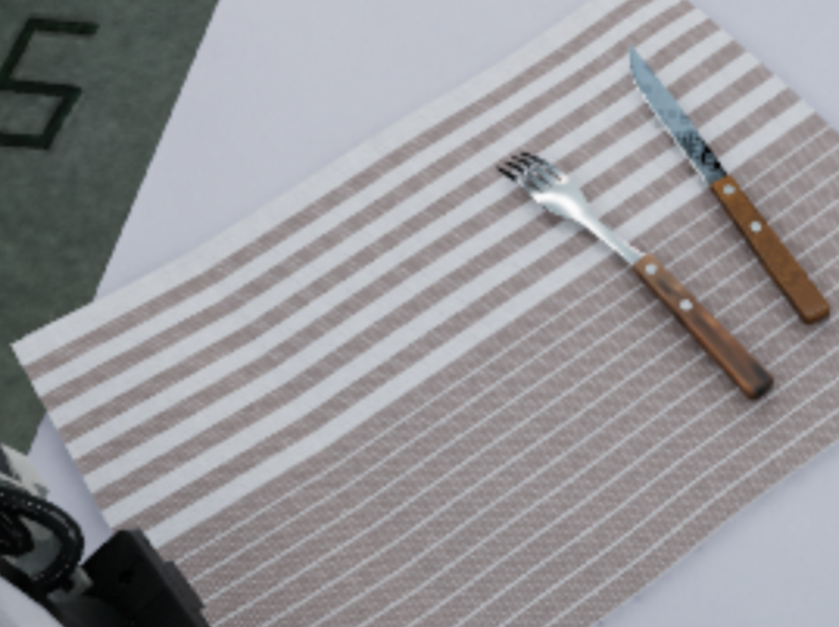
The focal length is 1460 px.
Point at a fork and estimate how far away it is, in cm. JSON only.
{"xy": [569, 204], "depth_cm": 80.2}
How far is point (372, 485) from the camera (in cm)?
73.7
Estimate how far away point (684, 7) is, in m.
0.887
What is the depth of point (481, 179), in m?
0.836
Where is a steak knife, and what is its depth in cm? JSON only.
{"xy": [762, 235], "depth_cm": 77.5}
